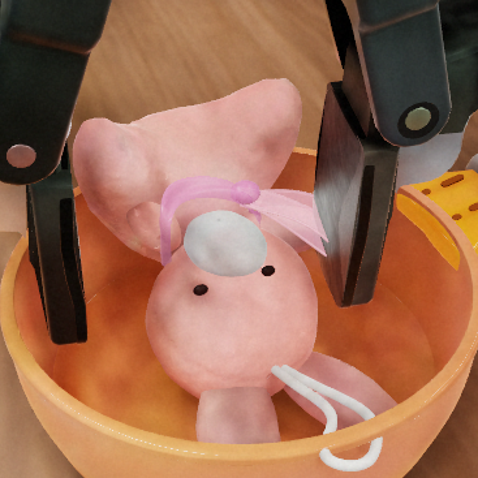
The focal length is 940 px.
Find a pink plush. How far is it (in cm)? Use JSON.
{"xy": [160, 180], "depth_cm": 17.5}
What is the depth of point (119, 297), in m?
0.207
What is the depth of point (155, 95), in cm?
27.5
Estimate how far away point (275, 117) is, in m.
0.190
